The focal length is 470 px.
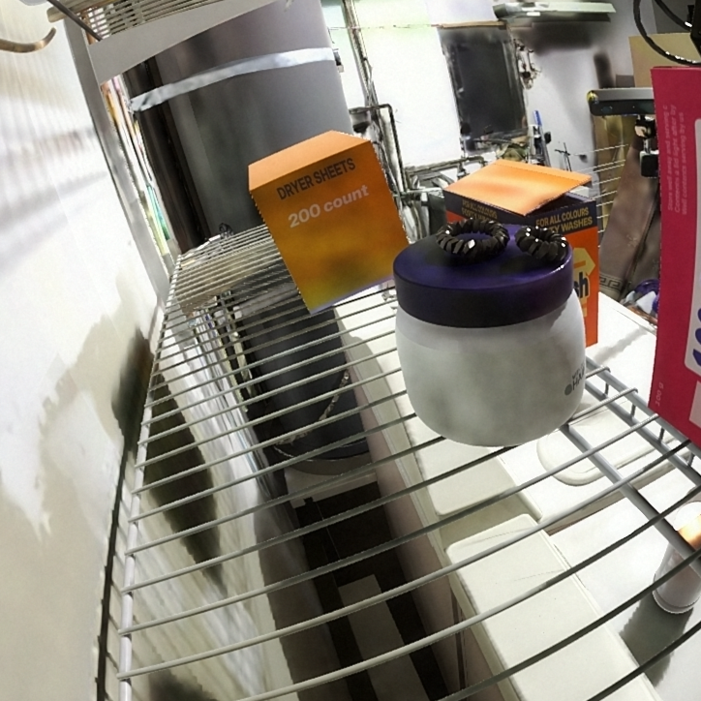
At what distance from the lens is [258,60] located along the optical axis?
890 millimetres

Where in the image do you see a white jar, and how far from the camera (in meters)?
[543,383], 0.200 meters

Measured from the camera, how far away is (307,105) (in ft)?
3.209

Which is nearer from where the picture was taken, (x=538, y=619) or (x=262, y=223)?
(x=538, y=619)

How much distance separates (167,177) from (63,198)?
1.050 meters

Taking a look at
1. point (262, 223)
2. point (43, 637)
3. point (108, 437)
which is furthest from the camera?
point (262, 223)

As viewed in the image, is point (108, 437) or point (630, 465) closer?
point (108, 437)

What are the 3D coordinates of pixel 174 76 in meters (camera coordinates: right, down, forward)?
(-0.410, -0.651, 0.940)

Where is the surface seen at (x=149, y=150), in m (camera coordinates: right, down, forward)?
(-0.519, -0.527, 1.087)

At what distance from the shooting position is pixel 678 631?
34.1 centimetres

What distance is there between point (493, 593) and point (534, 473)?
236mm

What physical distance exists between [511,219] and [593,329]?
0.873ft

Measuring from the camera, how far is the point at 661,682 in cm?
30.4

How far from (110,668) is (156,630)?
7.9 centimetres

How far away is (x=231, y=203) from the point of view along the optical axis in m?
1.068

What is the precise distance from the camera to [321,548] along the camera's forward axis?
1514 mm

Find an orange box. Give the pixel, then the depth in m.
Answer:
[343,215], 0.374 m

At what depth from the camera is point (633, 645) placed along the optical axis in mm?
349

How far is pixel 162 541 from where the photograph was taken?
8.66 inches
